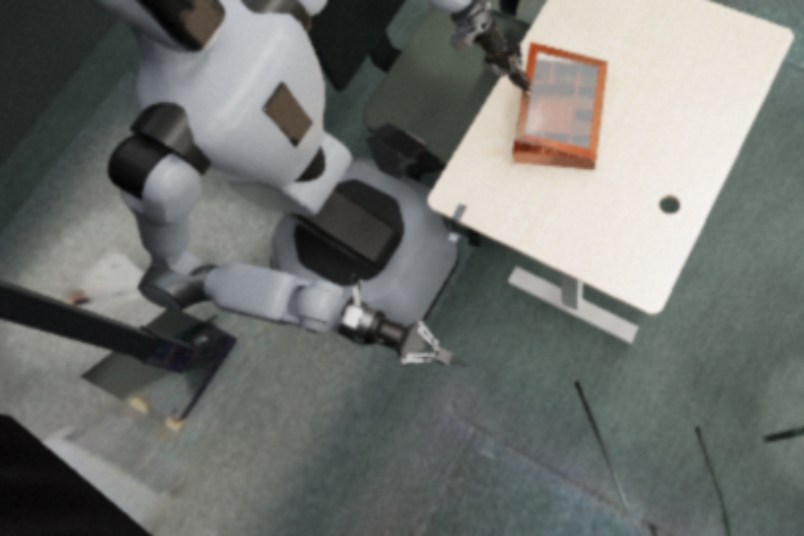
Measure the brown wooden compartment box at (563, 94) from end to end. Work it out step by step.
Actual size ≈ 27.7 cm
Edge pixels: (552, 165), (570, 51)
Apparent size = √((570 - 552)² + (165 - 51)²) = 115 px
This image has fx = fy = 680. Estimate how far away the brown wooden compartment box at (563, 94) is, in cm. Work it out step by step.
Depth = focal length × actual size / apparent size = 680 × 27.7 / 115 = 163.8 cm
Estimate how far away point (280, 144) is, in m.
1.225
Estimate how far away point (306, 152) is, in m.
1.378
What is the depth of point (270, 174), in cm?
127.6
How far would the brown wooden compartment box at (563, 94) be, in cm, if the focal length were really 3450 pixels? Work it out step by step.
Depth = focal length × actual size / apparent size = 3450 × 27.7 / 115 = 831.0 cm
